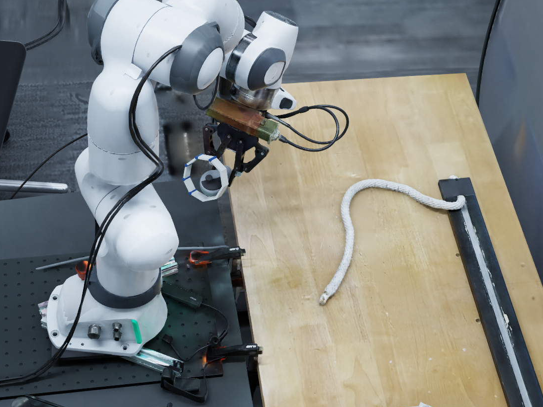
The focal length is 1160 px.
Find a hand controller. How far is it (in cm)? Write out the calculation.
Pixel: (217, 183)
Endpoints: (202, 201), (210, 155)
Span in the image = sqrt((210 - 202)^2 + (201 - 155)^2) = 47 px
Physical span: about 9.1 cm
Distance = focal length * physical span / span in the image = 1160 * 9.1 / 47 = 224.6 cm
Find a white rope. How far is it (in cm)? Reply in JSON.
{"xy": [363, 185], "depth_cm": 247.5}
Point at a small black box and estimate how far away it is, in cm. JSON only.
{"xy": [165, 289], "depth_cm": 224.5}
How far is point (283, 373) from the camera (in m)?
2.18
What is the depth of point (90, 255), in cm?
187.4
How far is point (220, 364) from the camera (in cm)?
215.9
